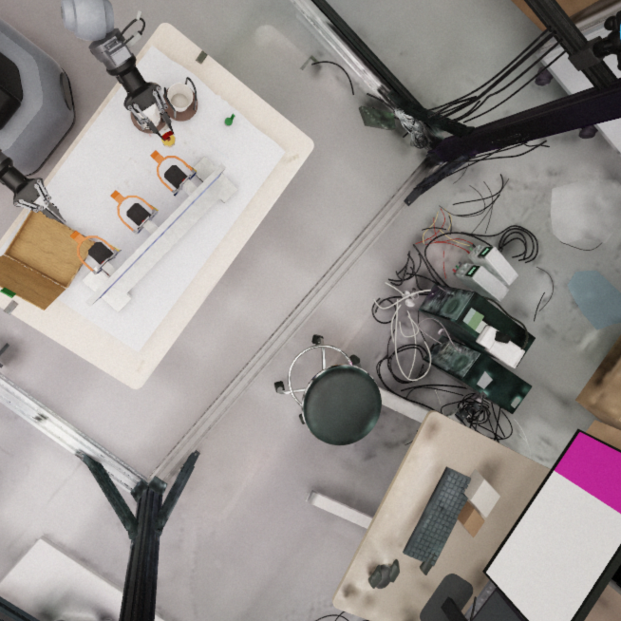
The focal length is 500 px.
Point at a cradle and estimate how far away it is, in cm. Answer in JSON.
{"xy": [135, 214], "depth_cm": 140.0}
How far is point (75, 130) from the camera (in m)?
2.070
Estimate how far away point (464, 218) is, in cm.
246.2
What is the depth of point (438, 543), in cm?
184.2
